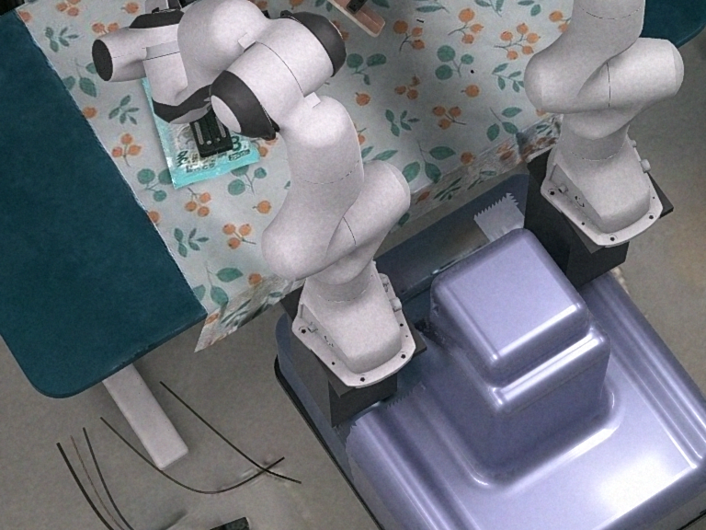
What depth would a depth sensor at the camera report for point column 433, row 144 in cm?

398 cm.

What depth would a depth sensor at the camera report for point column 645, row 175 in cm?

392 cm.

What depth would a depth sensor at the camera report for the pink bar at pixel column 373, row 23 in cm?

394 cm.

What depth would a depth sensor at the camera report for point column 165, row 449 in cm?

450 cm.

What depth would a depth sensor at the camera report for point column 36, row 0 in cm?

411 cm.

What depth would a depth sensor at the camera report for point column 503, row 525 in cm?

406 cm.

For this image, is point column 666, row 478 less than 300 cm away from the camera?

No.

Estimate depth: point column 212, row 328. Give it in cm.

390 cm.

